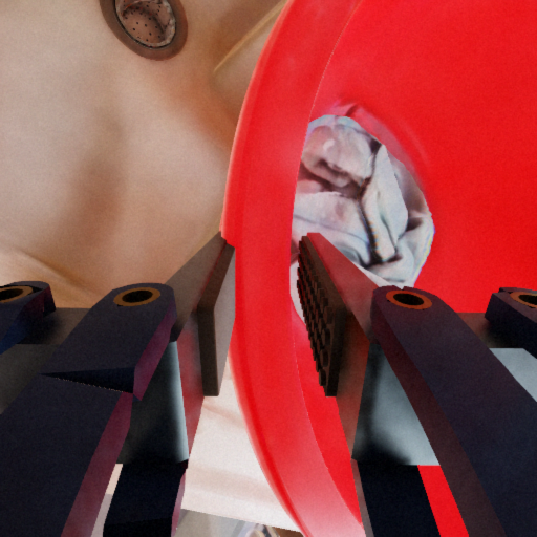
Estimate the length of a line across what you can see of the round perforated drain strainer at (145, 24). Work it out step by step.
True size ≈ 7.6 cm
Edge pixels: (120, 24), (175, 24)
Size in the image = 175 - 120 = 55 px
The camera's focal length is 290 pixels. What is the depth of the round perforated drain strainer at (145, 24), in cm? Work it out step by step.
Depth = focal length * true size / size in the image = 290 * 7.6 / 55 = 40.1 cm
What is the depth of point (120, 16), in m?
0.386
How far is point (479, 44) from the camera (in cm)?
20.7
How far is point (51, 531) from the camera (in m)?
0.015
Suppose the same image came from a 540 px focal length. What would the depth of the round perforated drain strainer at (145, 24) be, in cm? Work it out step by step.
Depth = focal length * true size / size in the image = 540 * 7.6 / 55 = 74.6 cm
